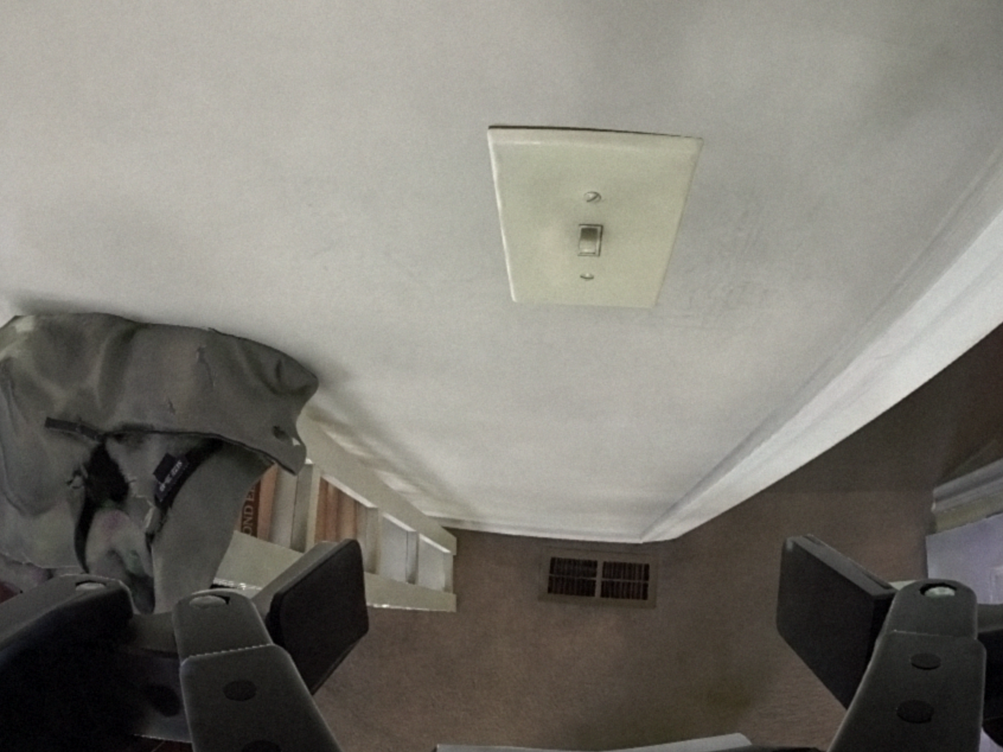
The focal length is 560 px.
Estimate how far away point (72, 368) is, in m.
0.352
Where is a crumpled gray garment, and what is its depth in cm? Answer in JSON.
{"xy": [42, 467], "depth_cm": 29.9}
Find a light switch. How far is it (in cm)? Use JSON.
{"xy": [562, 174], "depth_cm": 20.6}
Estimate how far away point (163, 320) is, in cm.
38.0
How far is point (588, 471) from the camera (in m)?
0.676
